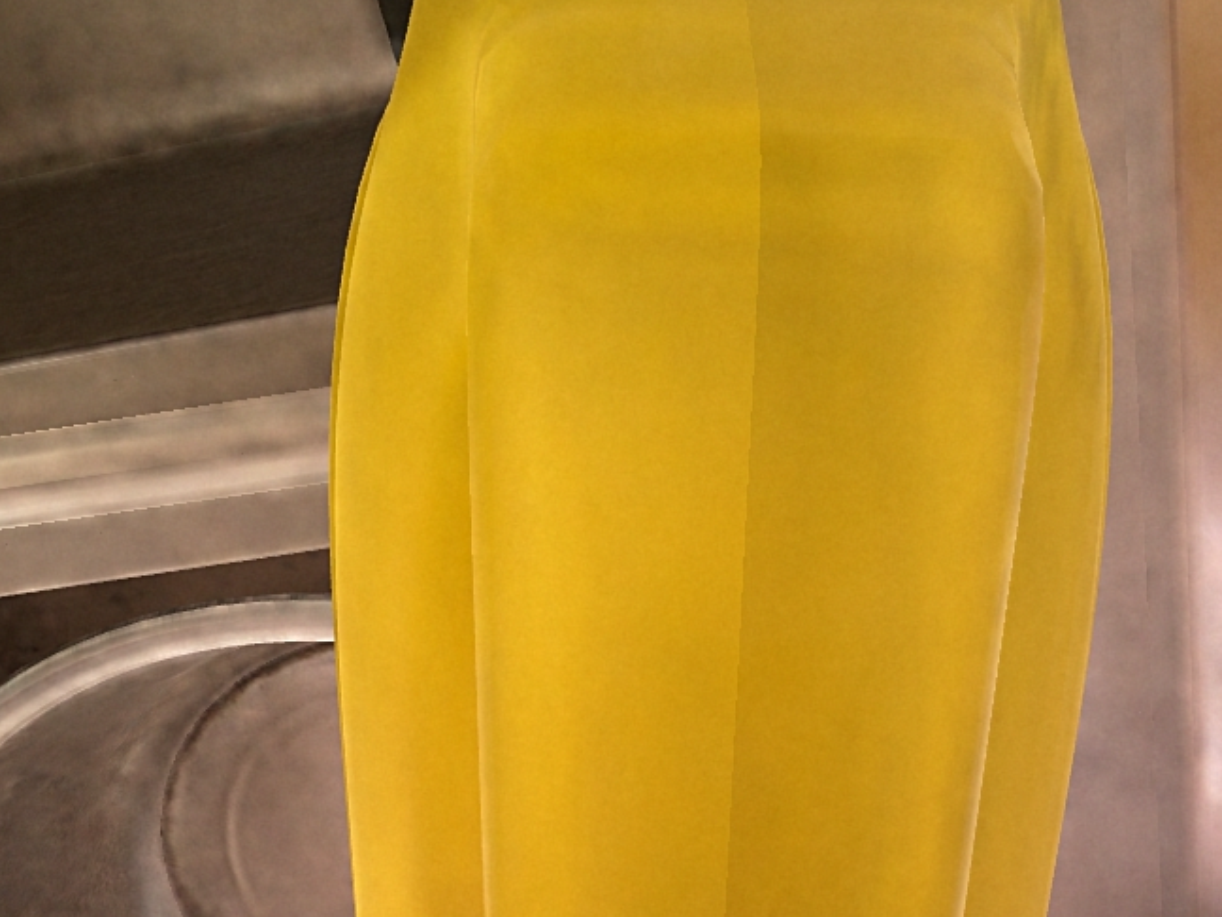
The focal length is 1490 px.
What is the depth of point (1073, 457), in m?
0.11
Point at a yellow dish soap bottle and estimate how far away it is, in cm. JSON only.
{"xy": [862, 466], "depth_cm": 5.8}
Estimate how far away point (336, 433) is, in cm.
11.8
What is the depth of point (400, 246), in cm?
10.5
